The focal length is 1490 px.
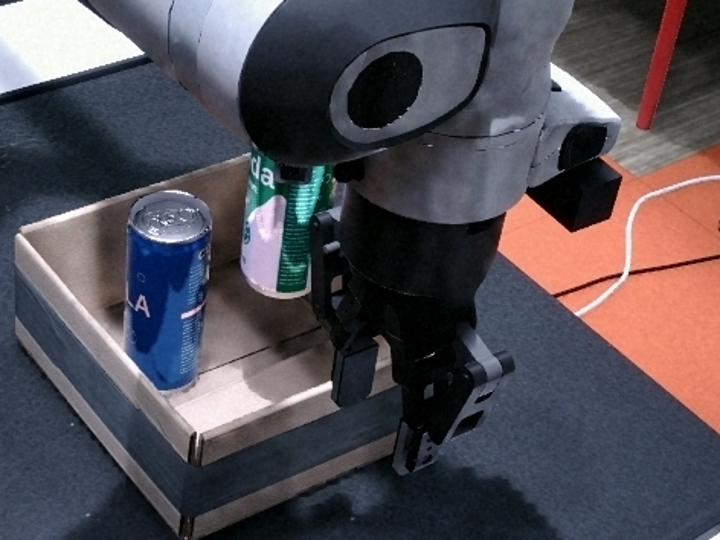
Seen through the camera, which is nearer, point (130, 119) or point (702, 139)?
point (130, 119)

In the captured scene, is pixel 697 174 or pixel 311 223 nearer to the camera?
pixel 311 223

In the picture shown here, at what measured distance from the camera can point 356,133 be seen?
0.537m

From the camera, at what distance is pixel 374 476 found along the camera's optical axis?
96.7 centimetres

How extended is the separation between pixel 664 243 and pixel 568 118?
177.3 centimetres

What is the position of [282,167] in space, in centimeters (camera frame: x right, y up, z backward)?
(-4.3, 5.7, -83.3)

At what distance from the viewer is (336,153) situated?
0.541 meters

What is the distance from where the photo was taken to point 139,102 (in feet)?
4.137

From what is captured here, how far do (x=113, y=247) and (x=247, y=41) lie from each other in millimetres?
531

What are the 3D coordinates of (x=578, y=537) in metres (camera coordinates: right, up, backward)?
(0.139, -0.170, -0.948)

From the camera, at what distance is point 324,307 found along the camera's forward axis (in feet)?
2.511

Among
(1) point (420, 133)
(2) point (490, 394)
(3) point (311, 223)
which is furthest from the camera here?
(3) point (311, 223)

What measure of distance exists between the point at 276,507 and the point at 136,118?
43.3 cm

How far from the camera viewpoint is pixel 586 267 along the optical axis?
7.572 feet

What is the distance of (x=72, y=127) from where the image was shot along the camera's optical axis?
4.008 feet

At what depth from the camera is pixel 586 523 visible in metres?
0.958

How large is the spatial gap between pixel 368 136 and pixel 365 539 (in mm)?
440
